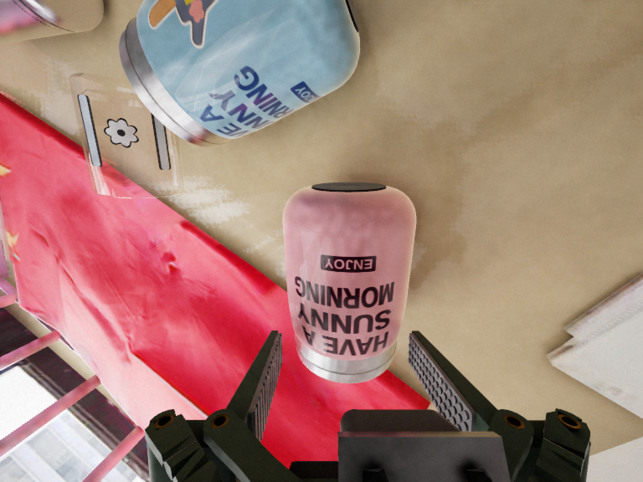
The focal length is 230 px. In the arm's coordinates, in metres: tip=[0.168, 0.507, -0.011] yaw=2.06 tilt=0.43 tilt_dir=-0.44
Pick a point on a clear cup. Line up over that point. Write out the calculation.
Clear cup: at (146, 156)
Where the gripper would land: (355, 303)
Offset right in the picture ≈ -0.168 m
Offset up in the picture ≈ 0.127 m
Picture right, in the arm's axes = (cos(yaw), sin(yaw)) = (cos(2.06), sin(2.06)) = (-0.470, 0.883)
Picture up, in the arm's axes = (-sin(yaw), cos(yaw)) = (-0.883, -0.470)
Move = offset right · picture right + offset up · picture up = -0.168 · (-0.470, 0.883) + 0.127 · (-0.883, -0.470) = (-0.033, -0.208) m
New position = tip + move = (0.168, 0.507) + (-0.033, -0.208) = (0.135, 0.299) m
Distance to move = √((-0.033)² + (-0.208)²) = 0.211 m
Already lined up (within 0.02 m)? 0.211 ≥ 0.02, so no
